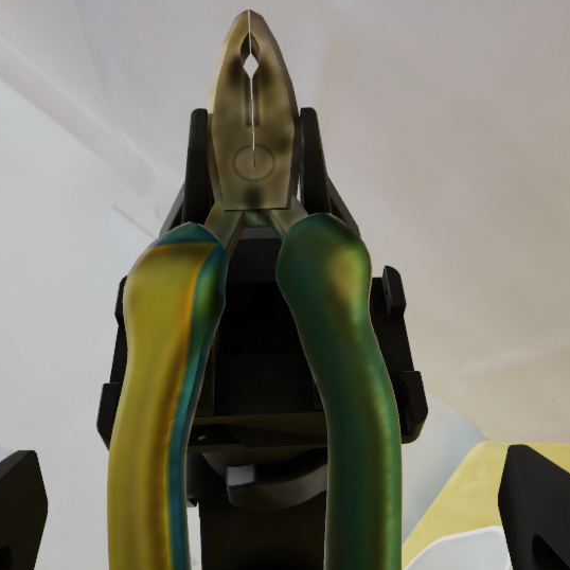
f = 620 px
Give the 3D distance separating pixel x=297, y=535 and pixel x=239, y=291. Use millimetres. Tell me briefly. Straight line: 112mm.
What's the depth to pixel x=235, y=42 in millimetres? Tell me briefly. It's 153mm away.
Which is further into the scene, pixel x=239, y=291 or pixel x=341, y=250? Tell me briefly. The farther one is pixel x=239, y=291.
